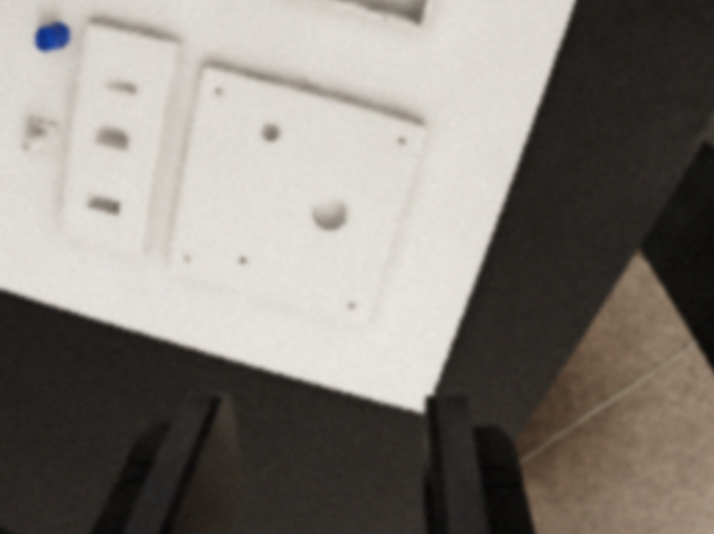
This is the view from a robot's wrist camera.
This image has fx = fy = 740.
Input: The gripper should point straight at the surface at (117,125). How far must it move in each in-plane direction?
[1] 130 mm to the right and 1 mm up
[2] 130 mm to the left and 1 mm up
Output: [2]
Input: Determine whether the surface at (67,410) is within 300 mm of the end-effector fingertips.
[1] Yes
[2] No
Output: [2]
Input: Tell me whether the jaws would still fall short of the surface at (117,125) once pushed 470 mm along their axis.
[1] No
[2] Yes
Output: [1]
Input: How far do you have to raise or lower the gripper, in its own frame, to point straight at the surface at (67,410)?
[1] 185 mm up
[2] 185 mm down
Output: [2]
